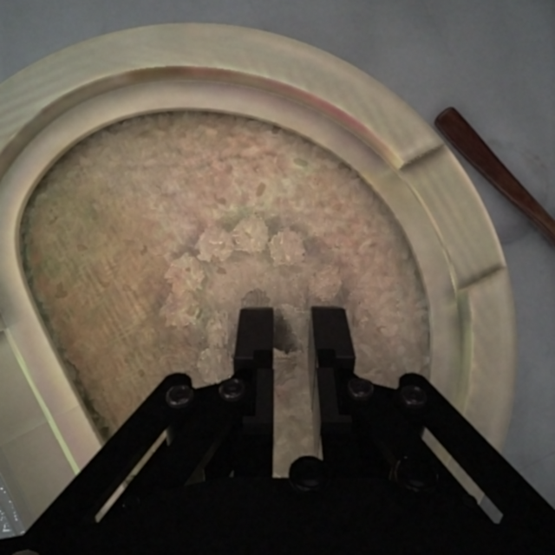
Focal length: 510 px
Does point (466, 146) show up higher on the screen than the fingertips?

yes

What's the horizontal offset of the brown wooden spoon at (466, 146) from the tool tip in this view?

4.3 in right

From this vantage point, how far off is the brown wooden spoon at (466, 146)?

11.8 in

